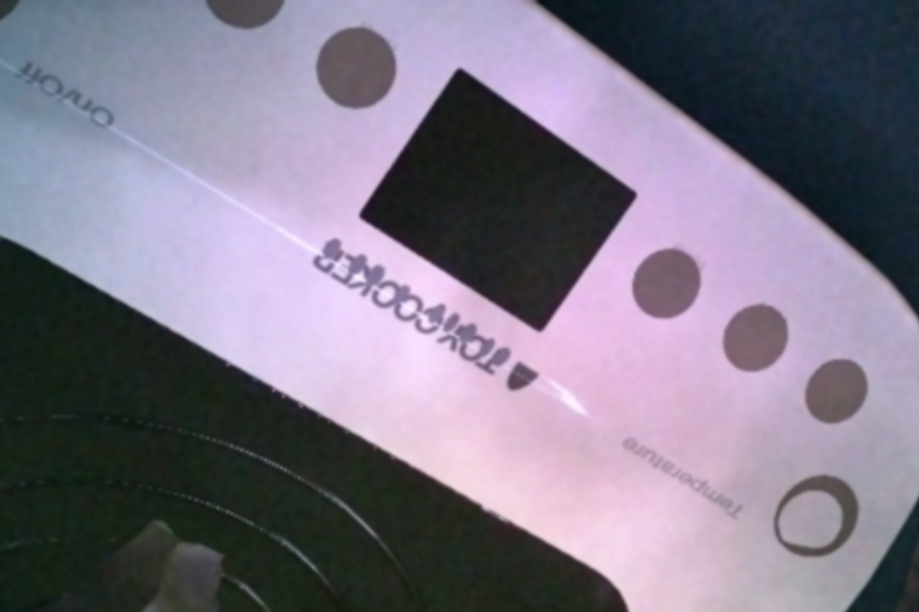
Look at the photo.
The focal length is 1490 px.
Input: Robot, how far up or down in your own frame do you need to shift to line up with the surface at [573, 56]?
Output: 0.031 meters up
Input: The surface at [392, 525] vs the surface at [854, 587], closer to tool tip?
Output: the surface at [392, 525]
Input: would 0.03 meters of forward travel leave the gripper short of the surface at [573, 56]
Output: yes
